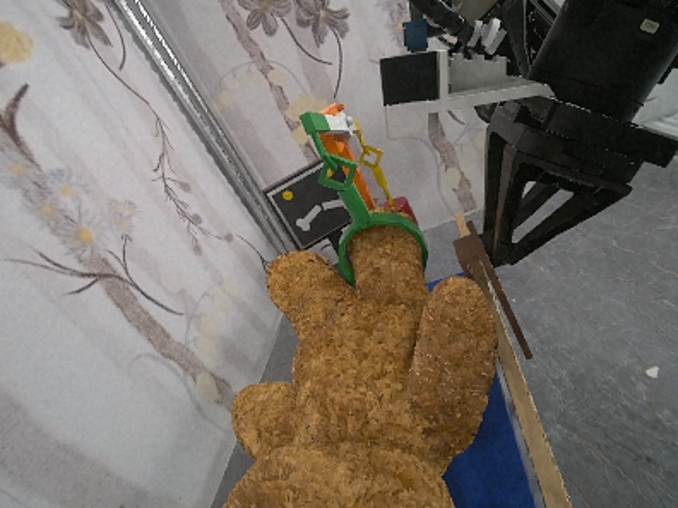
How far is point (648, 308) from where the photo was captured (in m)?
0.371

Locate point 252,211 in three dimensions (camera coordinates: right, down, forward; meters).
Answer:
(-0.199, -0.101, 0.857)

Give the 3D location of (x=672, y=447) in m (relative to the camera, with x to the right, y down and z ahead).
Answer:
(0.252, 0.146, 0.275)

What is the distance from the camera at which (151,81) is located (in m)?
0.690

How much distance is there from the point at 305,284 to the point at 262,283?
47.6cm

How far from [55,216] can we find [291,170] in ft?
1.468

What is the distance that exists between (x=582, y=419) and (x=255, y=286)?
23.30 inches

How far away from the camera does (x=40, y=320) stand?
0.402 m

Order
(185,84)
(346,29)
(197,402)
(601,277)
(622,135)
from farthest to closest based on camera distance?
(185,84) → (346,29) → (197,402) → (601,277) → (622,135)

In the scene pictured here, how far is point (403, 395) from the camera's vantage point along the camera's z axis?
20.6 cm

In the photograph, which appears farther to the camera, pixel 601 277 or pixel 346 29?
pixel 346 29

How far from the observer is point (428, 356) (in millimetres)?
191

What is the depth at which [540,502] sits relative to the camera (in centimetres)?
21.8

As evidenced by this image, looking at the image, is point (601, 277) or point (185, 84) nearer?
point (601, 277)

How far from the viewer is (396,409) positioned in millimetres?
198

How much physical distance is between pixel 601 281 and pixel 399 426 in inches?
14.54

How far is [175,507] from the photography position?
454 mm
